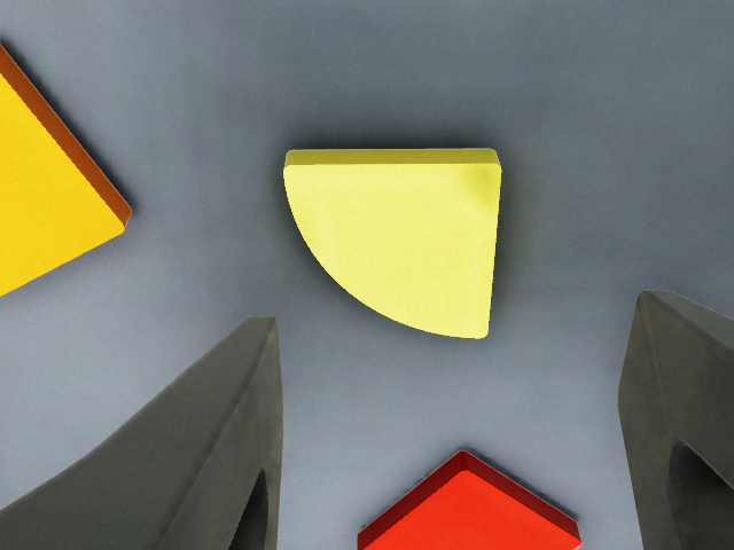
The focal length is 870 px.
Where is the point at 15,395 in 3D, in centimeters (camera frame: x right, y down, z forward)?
(-4.9, 1.7, 12.1)

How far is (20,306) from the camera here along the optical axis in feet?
0.37

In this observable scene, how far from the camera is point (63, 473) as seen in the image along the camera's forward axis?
4.9cm

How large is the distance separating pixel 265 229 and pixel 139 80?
0.075 feet

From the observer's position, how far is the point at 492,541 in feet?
0.43

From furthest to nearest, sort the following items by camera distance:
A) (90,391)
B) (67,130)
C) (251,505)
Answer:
(90,391) > (67,130) > (251,505)

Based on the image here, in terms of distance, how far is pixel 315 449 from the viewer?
12.8 centimetres

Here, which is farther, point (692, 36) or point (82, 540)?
point (692, 36)

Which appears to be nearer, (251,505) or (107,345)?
(251,505)

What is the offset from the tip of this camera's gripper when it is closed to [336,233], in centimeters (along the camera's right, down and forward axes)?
(-1.2, -1.3, 1.6)

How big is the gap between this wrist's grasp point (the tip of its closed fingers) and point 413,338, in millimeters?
30

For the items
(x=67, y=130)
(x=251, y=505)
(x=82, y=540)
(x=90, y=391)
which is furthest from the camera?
(x=90, y=391)

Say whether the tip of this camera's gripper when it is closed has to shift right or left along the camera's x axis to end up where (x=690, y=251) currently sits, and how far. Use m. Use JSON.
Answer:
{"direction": "right", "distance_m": 0.032}

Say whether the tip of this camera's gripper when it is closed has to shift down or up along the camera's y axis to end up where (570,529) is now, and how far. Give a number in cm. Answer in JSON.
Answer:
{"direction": "down", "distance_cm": 3.1}

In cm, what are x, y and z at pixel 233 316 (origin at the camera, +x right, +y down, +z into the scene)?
(-1.8, 0.5, 11.4)

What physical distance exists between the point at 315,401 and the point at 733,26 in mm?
70

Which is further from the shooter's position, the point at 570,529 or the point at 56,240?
the point at 570,529

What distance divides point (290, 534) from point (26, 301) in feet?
0.18

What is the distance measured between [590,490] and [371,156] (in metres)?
0.07

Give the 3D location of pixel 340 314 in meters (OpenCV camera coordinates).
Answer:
(-0.004, 0.005, 0.114)

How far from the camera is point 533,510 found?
0.422 feet

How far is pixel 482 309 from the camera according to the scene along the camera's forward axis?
0.11m

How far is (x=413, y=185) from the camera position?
0.10 metres

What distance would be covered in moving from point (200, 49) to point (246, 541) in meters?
0.05

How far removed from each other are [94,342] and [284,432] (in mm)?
30

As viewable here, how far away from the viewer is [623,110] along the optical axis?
99 millimetres

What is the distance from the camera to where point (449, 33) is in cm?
9.4
